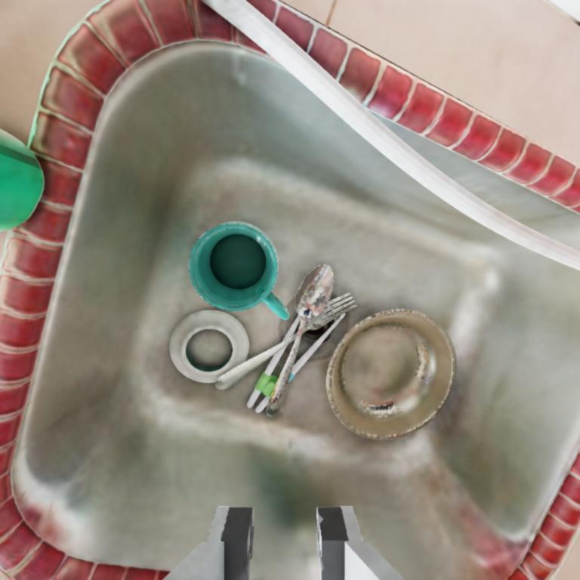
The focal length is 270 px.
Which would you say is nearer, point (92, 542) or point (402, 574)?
point (92, 542)

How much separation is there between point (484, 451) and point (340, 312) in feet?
0.699

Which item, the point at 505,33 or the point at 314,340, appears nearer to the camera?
the point at 505,33

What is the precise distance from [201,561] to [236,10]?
217mm

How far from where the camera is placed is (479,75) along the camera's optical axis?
15.4 centimetres

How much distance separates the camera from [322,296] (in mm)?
312

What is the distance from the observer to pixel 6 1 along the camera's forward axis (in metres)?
0.119

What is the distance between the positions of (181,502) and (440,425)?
12.09 inches

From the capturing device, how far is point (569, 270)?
0.845ft

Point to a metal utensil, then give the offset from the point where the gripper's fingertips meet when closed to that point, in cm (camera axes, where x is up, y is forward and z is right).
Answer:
(248, 365), offset (0.9, 19.9, -4.6)

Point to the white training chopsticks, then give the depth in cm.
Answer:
(261, 385), 31.8 cm

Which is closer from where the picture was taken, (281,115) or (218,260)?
(281,115)

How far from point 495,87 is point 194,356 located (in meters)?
0.336

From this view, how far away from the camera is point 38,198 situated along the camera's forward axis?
12.8 cm

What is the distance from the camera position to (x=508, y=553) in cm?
25.0

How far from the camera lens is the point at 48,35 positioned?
0.123 meters

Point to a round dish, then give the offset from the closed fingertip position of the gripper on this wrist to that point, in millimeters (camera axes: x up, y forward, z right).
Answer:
(414, 353), offset (14, 239, 164)

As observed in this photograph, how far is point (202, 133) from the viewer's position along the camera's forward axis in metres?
0.225

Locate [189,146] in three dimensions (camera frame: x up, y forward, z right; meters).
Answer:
(0.121, 0.231, -0.086)

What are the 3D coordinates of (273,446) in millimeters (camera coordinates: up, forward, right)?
(-186, 324, -20)
